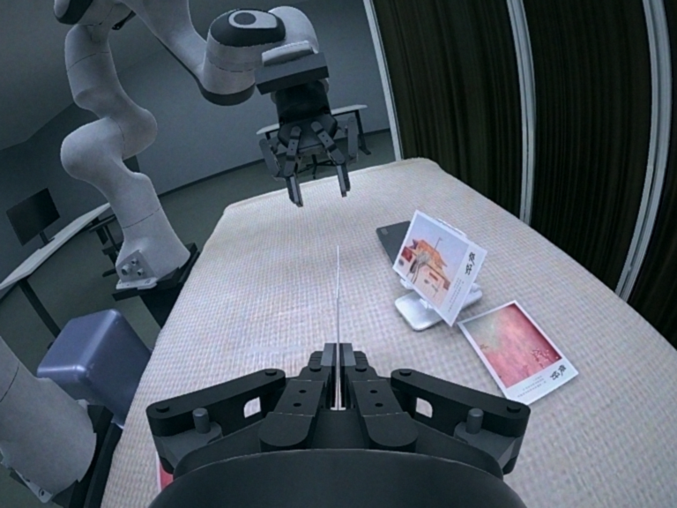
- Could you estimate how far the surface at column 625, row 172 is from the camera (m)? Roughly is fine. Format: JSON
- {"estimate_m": 0.50}
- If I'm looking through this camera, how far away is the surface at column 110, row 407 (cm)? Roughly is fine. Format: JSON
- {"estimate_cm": 41}
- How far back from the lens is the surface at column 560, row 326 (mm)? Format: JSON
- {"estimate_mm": 291}
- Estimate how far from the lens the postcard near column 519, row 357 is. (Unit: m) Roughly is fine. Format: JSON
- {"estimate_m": 0.27}
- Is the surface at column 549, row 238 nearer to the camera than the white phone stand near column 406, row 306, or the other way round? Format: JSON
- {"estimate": "white phone stand near column 406, row 306"}
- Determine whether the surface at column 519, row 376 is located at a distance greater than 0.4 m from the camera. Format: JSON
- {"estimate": false}
